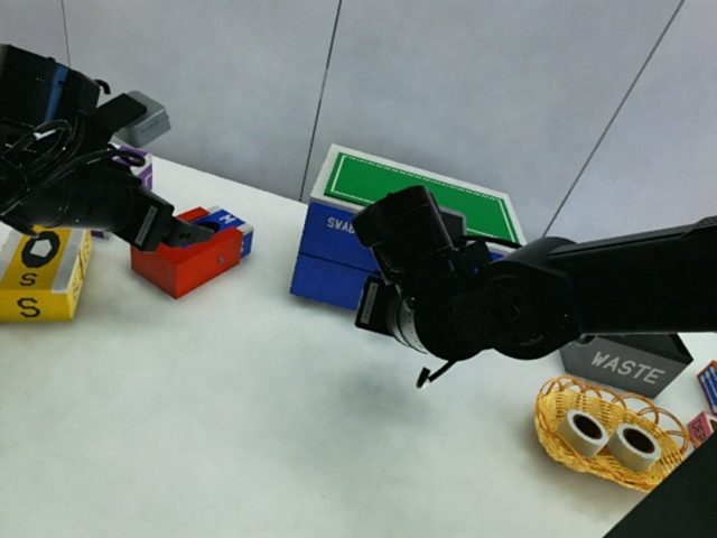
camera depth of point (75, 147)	32.9 cm.
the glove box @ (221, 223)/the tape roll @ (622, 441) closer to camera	The tape roll.
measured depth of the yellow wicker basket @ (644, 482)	41.2 cm.
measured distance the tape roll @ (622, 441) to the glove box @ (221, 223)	52.2 cm.
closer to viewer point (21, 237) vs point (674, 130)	Point (21, 237).
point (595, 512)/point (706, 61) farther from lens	Point (706, 61).
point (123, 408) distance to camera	40.3 cm.
